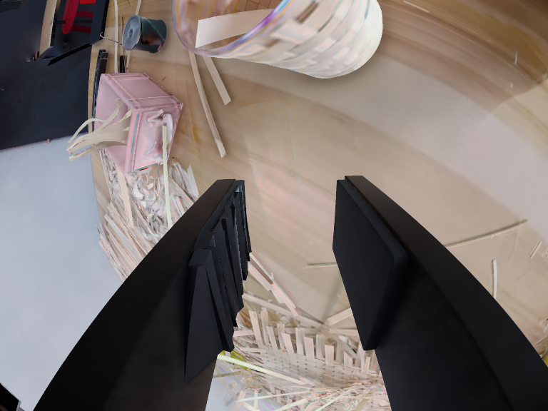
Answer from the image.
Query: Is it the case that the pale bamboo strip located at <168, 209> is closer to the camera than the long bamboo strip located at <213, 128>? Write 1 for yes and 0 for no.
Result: 0
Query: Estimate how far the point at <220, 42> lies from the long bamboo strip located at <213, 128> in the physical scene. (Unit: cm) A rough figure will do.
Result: 13 cm.
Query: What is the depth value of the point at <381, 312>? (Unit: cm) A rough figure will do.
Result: 4 cm.
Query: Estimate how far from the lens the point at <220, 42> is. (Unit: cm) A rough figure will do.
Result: 10 cm.
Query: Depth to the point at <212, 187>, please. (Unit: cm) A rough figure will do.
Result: 7 cm.
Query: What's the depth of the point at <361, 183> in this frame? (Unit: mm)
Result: 67 mm.
